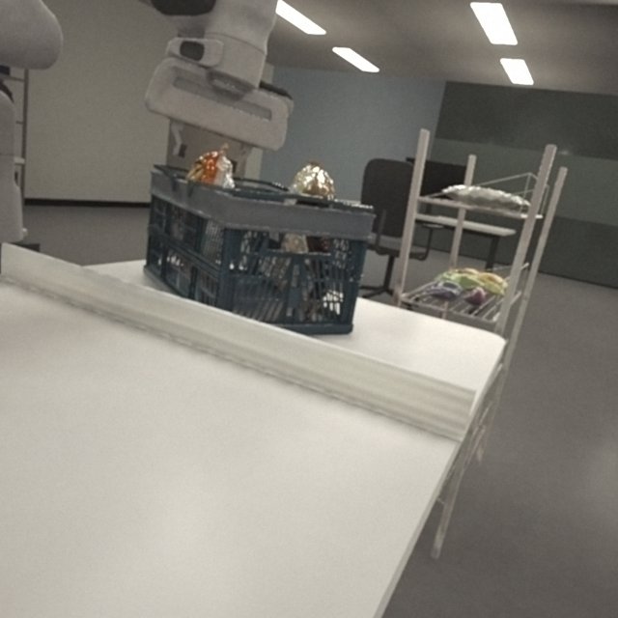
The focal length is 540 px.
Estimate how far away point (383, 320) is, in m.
0.810
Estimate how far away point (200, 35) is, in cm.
78.8
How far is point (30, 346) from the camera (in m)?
0.491
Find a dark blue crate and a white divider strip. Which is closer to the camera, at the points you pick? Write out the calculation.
Dark blue crate: at (224, 292), depth: about 59.0 cm
White divider strip: at (238, 332), depth: about 53.4 cm
Depths: 53.4 < 59.0
Answer: white divider strip
